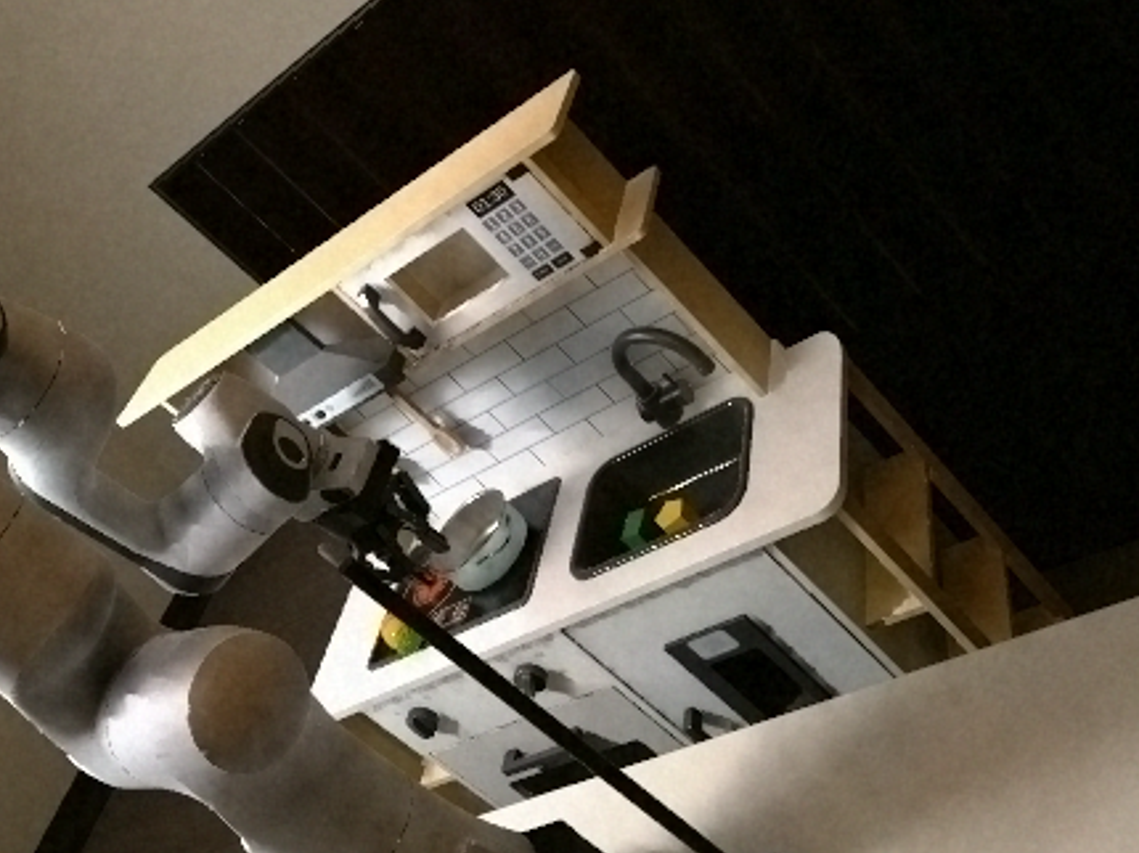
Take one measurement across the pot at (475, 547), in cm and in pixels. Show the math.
Physical size: about 11.0 cm
Edges: (445, 575), (513, 507)
Apparent size = sqrt((513 - 445)^2 + (575 - 507)^2) = 96 px
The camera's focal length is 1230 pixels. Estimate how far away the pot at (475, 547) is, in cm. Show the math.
Depth = focal length * physical size / apparent size = 1230 * 11.0 / 96 = 140.9 cm
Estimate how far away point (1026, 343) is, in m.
1.981
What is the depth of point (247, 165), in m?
2.262
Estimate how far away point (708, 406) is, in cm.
140.5
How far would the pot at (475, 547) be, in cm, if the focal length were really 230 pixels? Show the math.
Depth = focal length * physical size / apparent size = 230 * 11.0 / 96 = 26.4 cm
